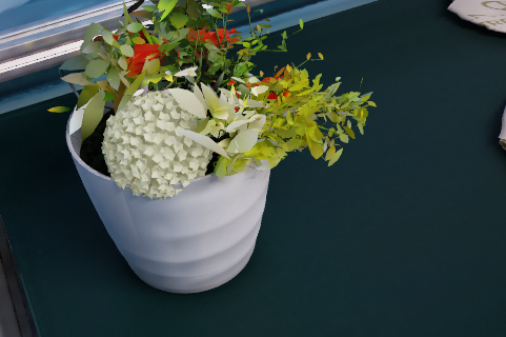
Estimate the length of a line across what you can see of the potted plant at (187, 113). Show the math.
Actual size ≈ 14.6 cm
Edges: (104, 27), (266, 194)
Size in the image = √((266 - 104)² + (194 - 27)²) = 233 px
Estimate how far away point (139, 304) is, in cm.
58.4
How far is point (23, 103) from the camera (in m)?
0.82
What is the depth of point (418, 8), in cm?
84.4
